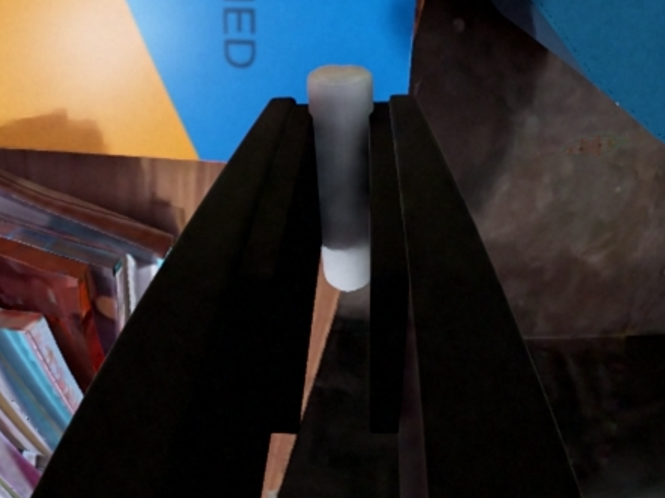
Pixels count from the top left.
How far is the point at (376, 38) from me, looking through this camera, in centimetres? 11.8
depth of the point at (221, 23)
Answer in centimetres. 11.7
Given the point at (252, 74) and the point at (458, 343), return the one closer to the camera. point at (458, 343)
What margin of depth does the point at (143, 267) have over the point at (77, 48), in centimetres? 4.0
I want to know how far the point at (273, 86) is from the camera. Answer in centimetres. 12.7
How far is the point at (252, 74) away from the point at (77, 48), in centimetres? 5.2
